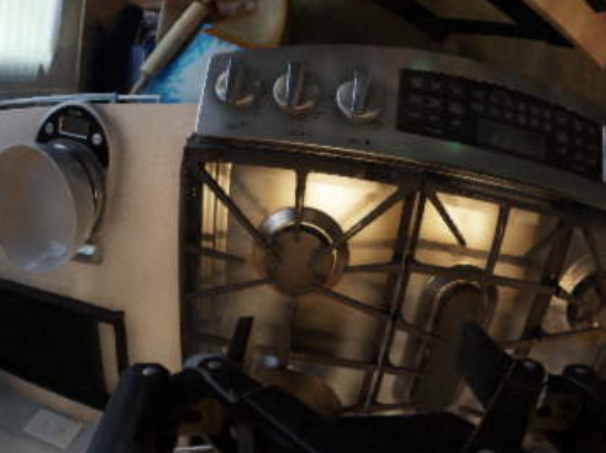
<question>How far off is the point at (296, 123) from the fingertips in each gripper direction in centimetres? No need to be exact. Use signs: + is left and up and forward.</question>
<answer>[3, 11, 30]</answer>
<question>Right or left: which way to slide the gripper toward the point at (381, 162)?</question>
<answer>right</answer>
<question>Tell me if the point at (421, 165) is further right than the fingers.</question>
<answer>yes</answer>
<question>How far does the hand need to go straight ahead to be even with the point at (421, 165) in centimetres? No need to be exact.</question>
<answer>29</answer>
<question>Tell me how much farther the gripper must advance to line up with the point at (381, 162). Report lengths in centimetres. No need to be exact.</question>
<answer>30</answer>
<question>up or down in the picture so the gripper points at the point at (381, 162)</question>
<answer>up</answer>
